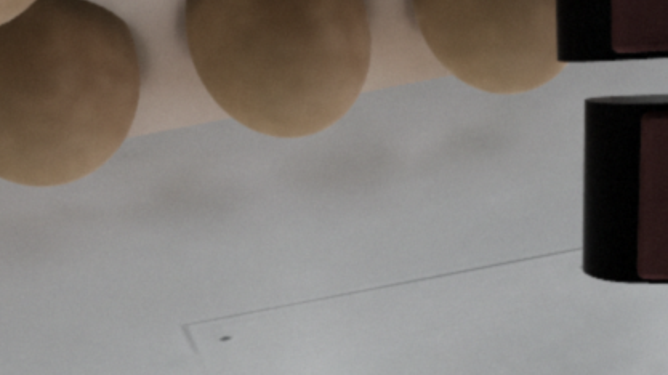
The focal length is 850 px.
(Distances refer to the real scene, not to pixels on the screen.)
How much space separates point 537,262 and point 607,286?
0.092 meters

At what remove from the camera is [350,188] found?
0.341 meters

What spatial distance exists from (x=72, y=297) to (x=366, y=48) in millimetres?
230

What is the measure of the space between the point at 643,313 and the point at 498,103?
1.160ft

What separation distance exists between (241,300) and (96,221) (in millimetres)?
109

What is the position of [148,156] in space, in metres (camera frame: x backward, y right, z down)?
(-0.293, -0.061, -0.010)

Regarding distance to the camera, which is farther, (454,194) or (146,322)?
(146,322)

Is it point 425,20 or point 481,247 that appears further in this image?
point 481,247

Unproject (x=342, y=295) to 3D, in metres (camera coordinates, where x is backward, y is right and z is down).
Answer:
(-0.439, 0.004, 0.056)

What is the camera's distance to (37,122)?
17.9 centimetres

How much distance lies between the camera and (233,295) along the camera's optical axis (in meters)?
0.409

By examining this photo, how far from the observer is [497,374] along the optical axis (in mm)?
655

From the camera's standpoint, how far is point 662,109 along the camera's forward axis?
11.4cm

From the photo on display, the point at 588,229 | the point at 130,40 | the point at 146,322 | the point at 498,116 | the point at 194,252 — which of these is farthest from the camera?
the point at 146,322

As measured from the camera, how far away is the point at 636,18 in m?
0.113

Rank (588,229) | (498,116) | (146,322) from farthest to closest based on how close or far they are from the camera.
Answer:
(146,322), (498,116), (588,229)

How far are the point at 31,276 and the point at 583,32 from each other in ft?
0.931

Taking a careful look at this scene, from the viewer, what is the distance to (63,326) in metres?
0.398

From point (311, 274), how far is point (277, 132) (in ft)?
0.725

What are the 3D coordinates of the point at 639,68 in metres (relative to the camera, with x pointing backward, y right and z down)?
(-0.306, 0.112, -0.044)

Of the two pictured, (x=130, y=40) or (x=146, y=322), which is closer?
(x=130, y=40)

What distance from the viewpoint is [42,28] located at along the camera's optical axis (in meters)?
0.182

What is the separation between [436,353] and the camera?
0.567 m
